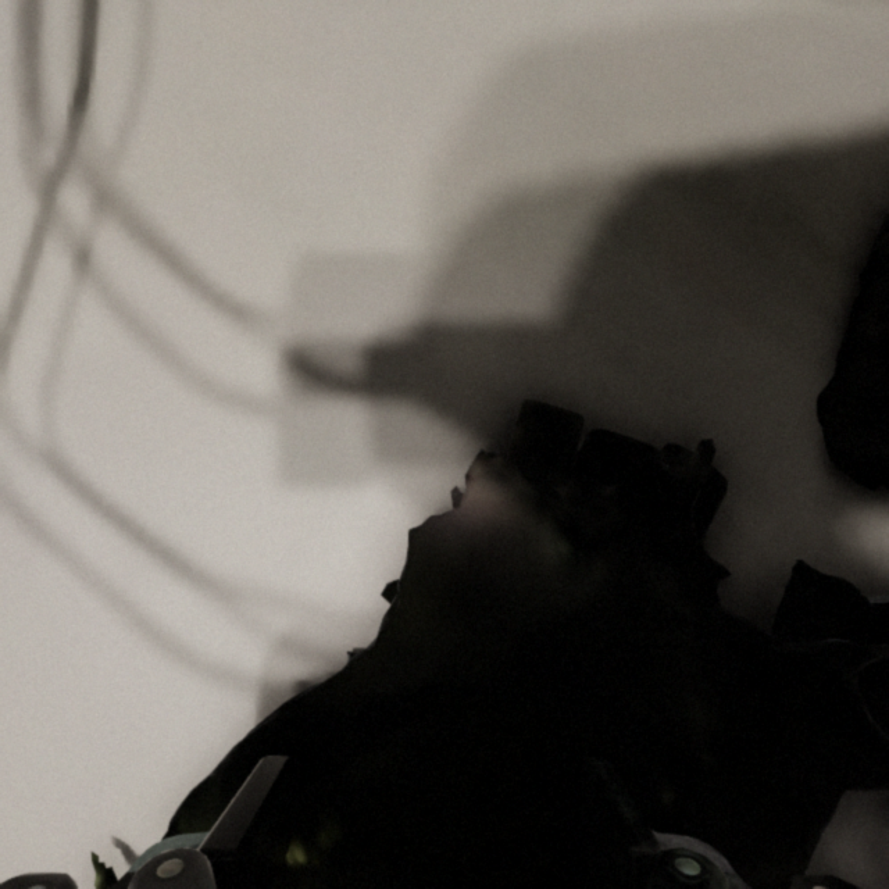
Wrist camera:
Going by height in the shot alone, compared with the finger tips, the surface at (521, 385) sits higher.
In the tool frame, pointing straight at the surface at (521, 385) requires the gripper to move up.
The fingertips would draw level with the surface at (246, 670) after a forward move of 0.02 m.
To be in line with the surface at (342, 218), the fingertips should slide 0.03 m to the left.
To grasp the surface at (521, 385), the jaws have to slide right.
